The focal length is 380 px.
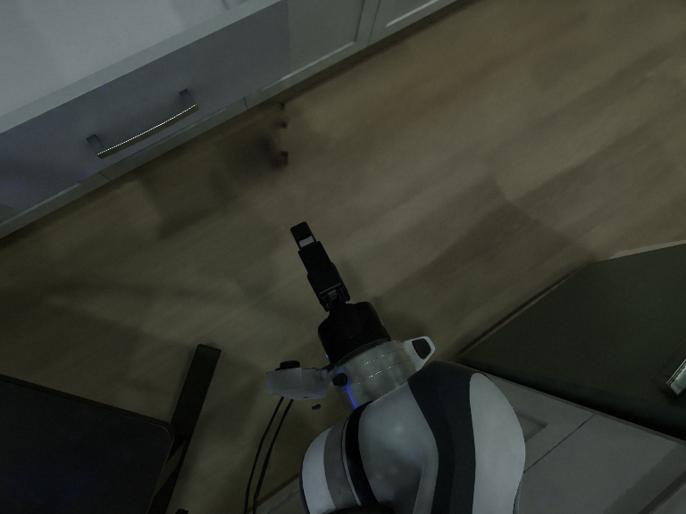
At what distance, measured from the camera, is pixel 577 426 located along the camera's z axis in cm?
64.8

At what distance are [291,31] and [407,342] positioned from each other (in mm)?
967

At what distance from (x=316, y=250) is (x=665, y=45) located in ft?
6.681

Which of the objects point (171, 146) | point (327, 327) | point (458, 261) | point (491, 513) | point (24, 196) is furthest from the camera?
point (458, 261)

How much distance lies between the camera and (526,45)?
1532 mm

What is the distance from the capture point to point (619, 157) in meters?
1.513

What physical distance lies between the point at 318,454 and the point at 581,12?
2.007 metres

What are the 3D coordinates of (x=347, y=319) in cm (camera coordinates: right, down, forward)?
(0.5, 6.8, 41.2)

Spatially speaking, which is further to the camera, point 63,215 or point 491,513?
point 63,215

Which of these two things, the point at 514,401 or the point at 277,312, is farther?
the point at 277,312

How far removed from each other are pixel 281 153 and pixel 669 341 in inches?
45.78

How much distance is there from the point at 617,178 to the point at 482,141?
56.4 cm

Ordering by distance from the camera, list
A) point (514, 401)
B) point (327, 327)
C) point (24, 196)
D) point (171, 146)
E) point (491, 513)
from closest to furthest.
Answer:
1. point (491, 513)
2. point (327, 327)
3. point (24, 196)
4. point (514, 401)
5. point (171, 146)

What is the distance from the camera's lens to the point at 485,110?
1.471 meters

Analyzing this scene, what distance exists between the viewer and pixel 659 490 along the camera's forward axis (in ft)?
1.524

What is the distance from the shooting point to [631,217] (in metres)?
1.484

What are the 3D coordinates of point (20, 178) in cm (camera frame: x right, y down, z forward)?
(-43.2, -10.6, 51.2)

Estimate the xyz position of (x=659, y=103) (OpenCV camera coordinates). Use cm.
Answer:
(130.1, -63.3, 157.0)

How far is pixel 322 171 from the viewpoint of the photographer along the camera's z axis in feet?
4.469

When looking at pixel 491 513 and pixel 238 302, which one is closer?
pixel 491 513

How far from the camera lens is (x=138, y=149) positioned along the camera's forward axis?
60.3 centimetres

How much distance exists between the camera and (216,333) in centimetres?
124.7

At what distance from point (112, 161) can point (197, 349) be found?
0.699 m
